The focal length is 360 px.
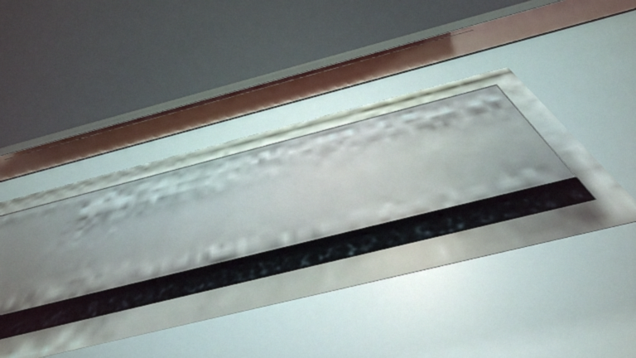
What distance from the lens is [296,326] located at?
15.5cm

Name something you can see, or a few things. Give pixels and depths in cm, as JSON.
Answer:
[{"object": "cable hatch", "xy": [195, 229], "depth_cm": 20.5}]

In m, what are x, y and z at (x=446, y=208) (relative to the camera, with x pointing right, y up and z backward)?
(0.063, -0.014, -0.177)

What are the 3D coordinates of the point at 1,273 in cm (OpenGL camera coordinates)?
(-19.1, -5.7, -21.7)

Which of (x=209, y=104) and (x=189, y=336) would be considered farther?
(x=209, y=104)

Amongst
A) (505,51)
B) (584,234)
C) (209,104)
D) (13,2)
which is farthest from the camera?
(209,104)

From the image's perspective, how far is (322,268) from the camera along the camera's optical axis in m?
0.17

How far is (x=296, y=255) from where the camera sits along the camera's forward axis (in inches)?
7.03

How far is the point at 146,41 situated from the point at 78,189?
119 millimetres

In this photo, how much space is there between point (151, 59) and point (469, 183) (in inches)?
7.78

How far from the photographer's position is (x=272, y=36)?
0.22m

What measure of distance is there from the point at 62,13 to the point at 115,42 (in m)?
0.03

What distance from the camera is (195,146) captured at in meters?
0.26

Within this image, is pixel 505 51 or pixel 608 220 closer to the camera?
pixel 608 220

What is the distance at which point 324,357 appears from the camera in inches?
5.68

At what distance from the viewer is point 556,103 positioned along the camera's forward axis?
206 mm

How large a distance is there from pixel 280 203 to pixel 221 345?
7.8 centimetres

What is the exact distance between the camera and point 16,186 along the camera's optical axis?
0.28m
